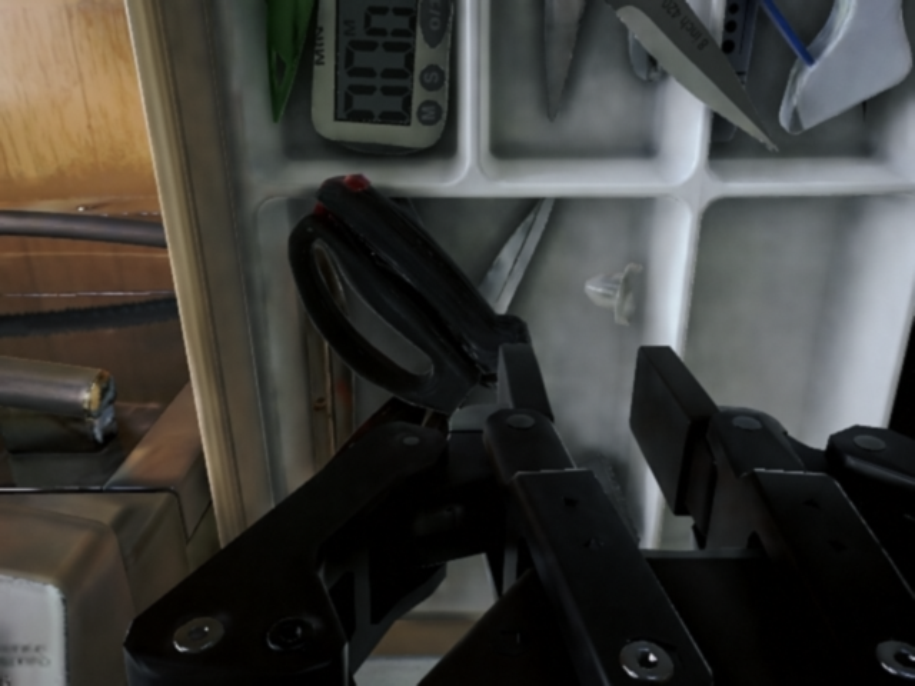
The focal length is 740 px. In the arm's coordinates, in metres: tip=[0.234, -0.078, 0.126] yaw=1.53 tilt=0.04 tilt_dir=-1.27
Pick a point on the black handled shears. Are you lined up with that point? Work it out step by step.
Black handled shears: pixel (448, 302)
Going straight down, the gripper lands at: (524, 208)
Gap right in the image ≈ -0.034 m
Gap up in the image ≈ -0.027 m
Image right, in the arm's axes = (cos(yaw), sin(yaw)) = (cos(1.53), sin(1.53)) = (0.041, 0.999)
Image up, in the arm's axes = (-sin(yaw), cos(yaw)) = (-0.999, 0.041)
Move = gap right · image right + gap up · image up = -0.034 · (0.041, 0.999) + (-0.027) · (-0.999, 0.041) = (0.026, -0.035) m
New position = tip + move = (0.234, -0.078) + (0.026, -0.035) = (0.260, -0.113) m
Length of the move = √(0.026² + (-0.035)²) = 0.044 m
Lined up (within 0.02 m)? 0.044 ≥ 0.02, so no
